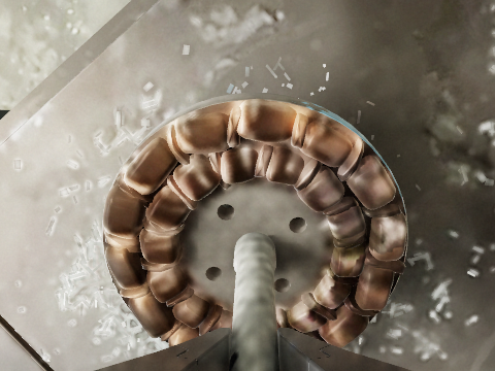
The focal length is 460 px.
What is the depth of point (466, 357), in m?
0.271
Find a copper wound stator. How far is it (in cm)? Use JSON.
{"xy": [161, 243], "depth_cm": 19.9}
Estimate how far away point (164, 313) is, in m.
0.216
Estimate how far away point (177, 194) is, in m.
0.193
